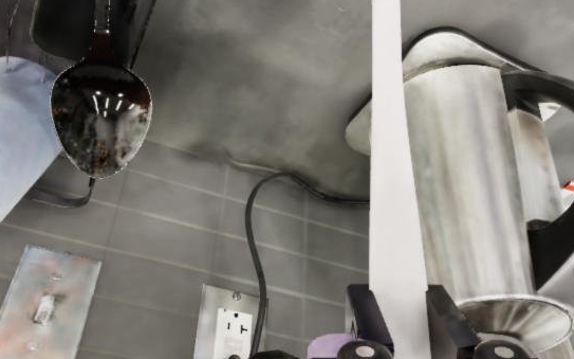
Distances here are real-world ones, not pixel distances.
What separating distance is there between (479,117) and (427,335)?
1.077ft

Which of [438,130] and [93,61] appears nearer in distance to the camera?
[93,61]

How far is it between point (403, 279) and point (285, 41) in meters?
0.372

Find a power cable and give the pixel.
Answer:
[248, 223]

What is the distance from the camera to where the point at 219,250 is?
558mm

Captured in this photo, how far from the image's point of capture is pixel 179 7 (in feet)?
1.542

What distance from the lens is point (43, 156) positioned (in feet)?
1.433

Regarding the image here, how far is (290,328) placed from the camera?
1.771ft

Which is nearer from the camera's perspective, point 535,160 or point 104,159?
point 104,159

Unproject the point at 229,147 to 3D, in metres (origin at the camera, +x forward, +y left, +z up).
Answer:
(0.606, 0.063, 0.035)

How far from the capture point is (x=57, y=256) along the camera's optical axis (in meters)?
0.480

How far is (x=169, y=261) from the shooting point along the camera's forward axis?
528 millimetres

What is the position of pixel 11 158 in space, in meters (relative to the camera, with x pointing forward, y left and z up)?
(0.405, 0.204, 0.016)

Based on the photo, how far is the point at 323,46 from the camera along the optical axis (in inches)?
19.52

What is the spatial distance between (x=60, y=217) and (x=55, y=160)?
6.6 centimetres

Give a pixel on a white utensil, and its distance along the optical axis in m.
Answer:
(393, 243), 0.159 m

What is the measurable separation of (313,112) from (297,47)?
83mm

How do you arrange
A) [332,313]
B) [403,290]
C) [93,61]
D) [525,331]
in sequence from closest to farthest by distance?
[403,290] < [93,61] < [525,331] < [332,313]

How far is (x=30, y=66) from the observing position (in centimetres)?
44.6
